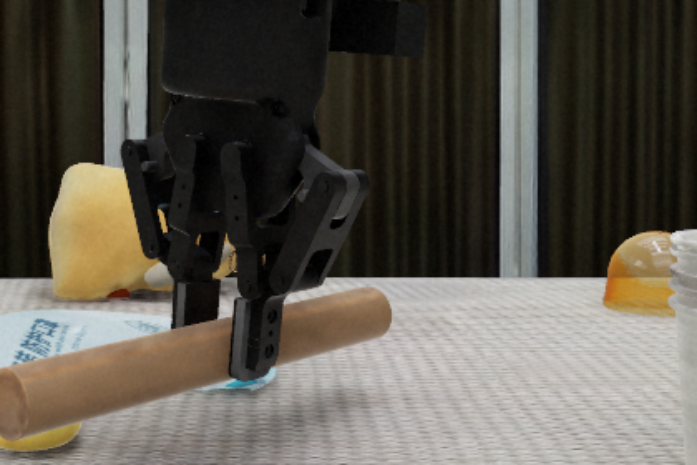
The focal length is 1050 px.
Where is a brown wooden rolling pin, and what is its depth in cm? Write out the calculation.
Pixel: (97, 379)
Edges: (105, 343), (120, 411)
Span in pixels = sqrt((120 - 105)^2 + (411 - 343)^2) = 70 px
Actual span: about 2.8 cm
Distance from the camera = focal length * actual span / span in pixels = 1050 * 2.8 / 70 = 42.0 cm
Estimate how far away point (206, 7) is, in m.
0.441
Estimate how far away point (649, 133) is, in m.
1.073
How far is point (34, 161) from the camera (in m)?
1.071
